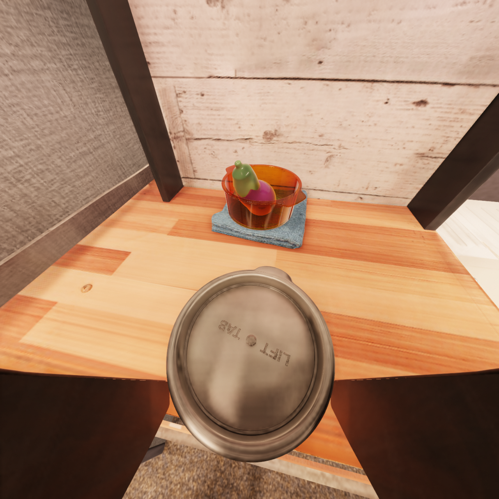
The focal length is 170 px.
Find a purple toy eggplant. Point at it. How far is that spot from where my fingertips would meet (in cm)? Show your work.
Where the fingertips would meet: pixel (250, 391), depth ~ 7.6 cm
Purple toy eggplant: pixel (257, 190), depth ~ 15.8 cm
Forward = object depth - fingertip depth = 15.8 - 7.6 = 8.2 cm
Right of the fingertips ~ 0.7 cm
Down from the fingertips ~ -11.9 cm
Total distance = sqrt(forward**2 + right**2 + down**2) = sqrt(8.2**2 + 0.7**2 + (-11.9)**2) = 14.5 cm
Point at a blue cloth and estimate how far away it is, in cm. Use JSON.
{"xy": [287, 234], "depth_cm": 17.7}
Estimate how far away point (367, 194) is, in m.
0.227
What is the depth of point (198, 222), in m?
0.207
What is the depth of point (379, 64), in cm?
14.4
